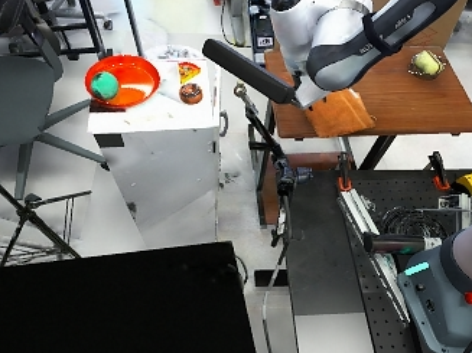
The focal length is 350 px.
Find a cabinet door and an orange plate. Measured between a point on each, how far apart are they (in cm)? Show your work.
Cabinet door: at (217, 146), depth ≈ 90.9 cm
Orange plate: at (130, 82), depth ≈ 89.8 cm
Gap in the image plane ≈ 27.6 cm
Depth gap = 90.9 - 89.8 = 1.1 cm
Total distance = √(gap in the image plane² + depth gap²) = √(27.6² + 1.1²) = 27.6 cm
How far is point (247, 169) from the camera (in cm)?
179.1
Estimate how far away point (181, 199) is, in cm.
112.3
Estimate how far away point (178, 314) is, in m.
0.752
